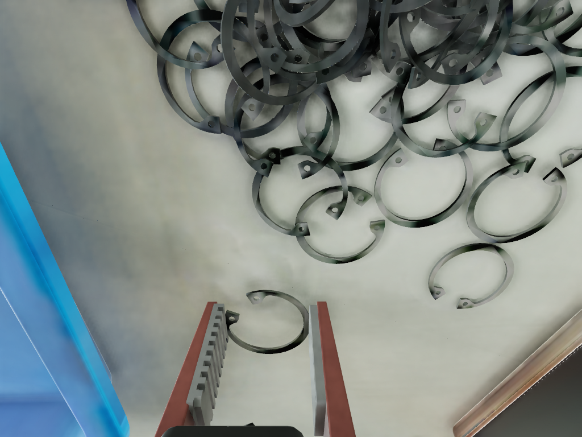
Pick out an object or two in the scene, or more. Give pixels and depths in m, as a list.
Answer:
- ring [306, 314]: 0.133 m

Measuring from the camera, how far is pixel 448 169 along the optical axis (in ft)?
0.394

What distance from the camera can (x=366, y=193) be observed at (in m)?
0.123

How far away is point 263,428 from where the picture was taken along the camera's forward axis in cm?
5.4

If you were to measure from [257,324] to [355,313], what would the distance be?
47 mm

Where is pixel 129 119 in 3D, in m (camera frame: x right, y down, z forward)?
(-0.054, -0.033, 0.112)

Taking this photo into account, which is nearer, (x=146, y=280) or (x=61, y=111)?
(x=61, y=111)

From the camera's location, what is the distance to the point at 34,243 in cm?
9.9

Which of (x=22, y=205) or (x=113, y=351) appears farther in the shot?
(x=113, y=351)

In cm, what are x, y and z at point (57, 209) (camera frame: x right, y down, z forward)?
(-9.0, -0.3, 12.9)

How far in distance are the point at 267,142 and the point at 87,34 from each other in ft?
0.205

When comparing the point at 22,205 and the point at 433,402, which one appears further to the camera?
the point at 433,402

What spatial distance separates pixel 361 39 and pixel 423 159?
0.048m

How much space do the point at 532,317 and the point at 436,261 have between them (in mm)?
61

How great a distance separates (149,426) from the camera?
0.202m

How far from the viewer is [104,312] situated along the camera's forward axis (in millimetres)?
155

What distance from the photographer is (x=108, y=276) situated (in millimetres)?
145

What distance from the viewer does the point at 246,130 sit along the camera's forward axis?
11.1cm
